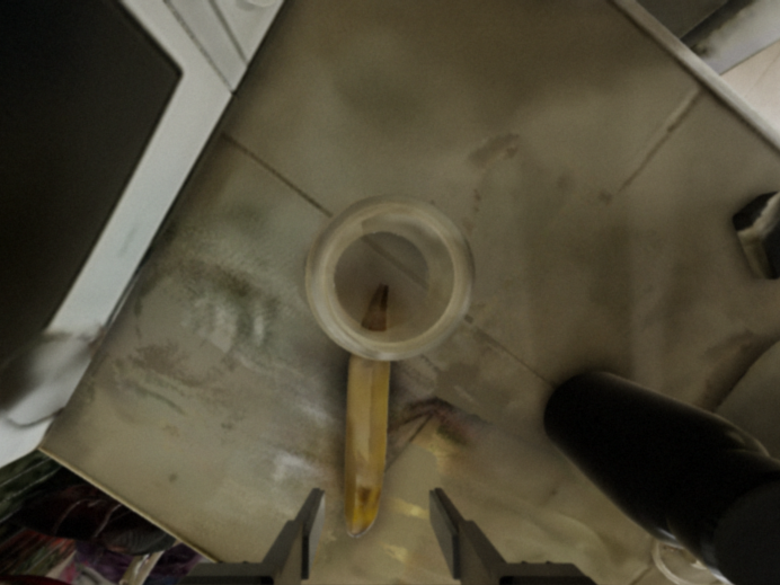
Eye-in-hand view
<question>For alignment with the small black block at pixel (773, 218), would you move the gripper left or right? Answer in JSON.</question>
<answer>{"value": "right"}</answer>
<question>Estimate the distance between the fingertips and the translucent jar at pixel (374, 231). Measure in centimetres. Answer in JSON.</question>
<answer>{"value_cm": 18.9}</answer>
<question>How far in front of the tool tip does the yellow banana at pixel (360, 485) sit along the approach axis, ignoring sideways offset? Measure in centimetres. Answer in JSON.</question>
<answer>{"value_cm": 7.0}</answer>
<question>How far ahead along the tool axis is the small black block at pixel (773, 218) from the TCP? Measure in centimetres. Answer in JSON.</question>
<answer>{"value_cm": 2.8}</answer>
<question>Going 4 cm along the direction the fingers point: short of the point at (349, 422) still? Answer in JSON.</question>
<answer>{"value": true}</answer>
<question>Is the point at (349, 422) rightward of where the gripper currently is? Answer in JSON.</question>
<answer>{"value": false}</answer>
